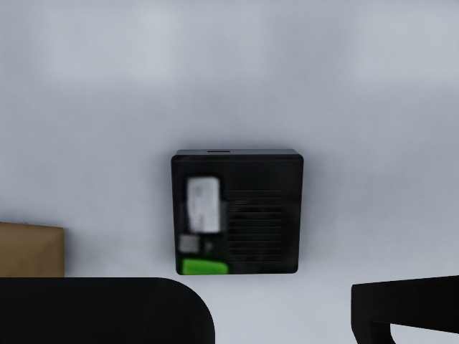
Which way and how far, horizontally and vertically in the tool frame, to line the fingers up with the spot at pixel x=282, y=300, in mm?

right: 41, down: 44

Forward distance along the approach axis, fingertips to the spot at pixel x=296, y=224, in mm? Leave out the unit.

76

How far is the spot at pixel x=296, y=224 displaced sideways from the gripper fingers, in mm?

right: 42

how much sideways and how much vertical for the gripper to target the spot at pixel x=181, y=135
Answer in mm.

left: 22, up: 63

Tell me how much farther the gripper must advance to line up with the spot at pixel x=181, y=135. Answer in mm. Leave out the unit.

86

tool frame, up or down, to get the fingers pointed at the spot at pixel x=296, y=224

up

